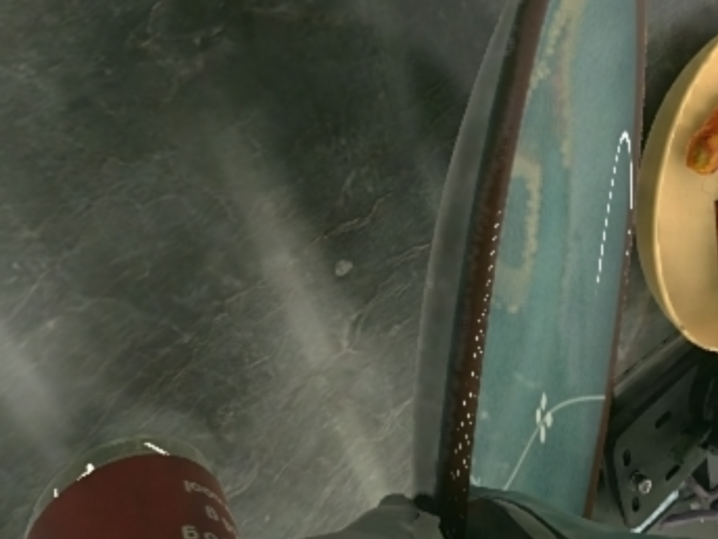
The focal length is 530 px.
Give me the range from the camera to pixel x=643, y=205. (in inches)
10.4 inches.
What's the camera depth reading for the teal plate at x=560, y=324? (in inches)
8.1 inches.
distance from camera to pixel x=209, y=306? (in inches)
7.9 inches.
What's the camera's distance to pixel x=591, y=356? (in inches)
8.8 inches.
